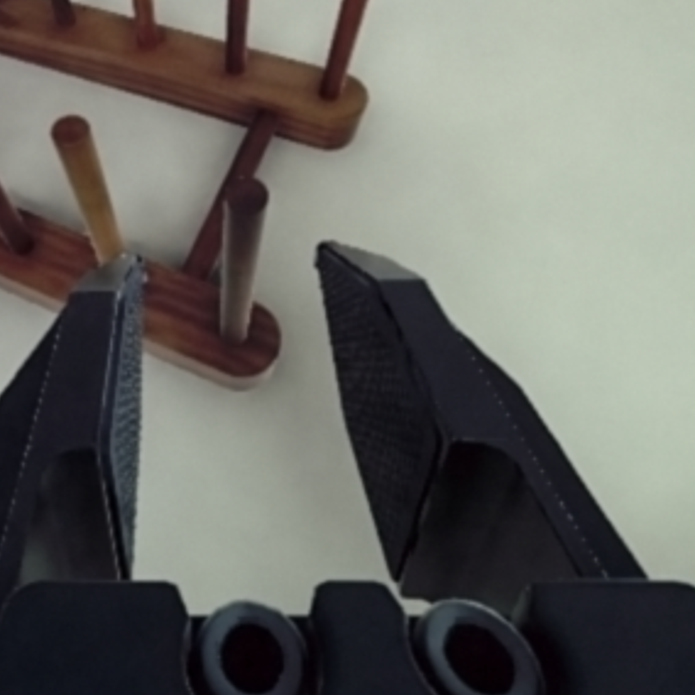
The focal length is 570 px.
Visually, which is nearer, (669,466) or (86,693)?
(86,693)

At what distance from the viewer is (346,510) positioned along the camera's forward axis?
0.18 m

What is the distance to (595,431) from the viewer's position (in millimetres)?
208

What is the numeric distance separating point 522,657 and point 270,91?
0.20 metres

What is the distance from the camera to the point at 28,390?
62 millimetres

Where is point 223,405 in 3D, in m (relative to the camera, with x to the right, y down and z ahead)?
(-0.042, 0.017, 0.182)

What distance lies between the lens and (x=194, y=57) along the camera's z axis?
7.74 inches

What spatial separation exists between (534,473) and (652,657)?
2.6 centimetres

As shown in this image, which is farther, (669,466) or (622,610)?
(669,466)

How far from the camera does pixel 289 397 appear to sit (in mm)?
188

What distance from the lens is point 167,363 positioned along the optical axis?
180mm

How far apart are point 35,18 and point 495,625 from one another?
9.86 inches

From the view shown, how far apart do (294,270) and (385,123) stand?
7.7 cm

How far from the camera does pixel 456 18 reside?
25.4 cm

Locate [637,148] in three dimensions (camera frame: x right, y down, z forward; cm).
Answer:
(10.3, -8.1, 24.9)

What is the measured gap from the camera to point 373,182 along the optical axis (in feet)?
0.72
